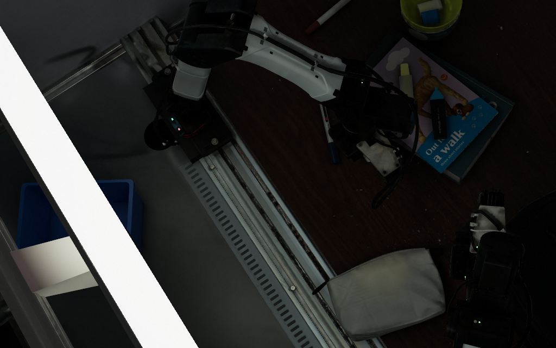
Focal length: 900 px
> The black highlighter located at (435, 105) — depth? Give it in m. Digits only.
1.63
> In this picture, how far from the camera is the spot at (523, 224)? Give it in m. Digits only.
1.52
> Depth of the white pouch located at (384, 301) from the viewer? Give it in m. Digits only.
1.55
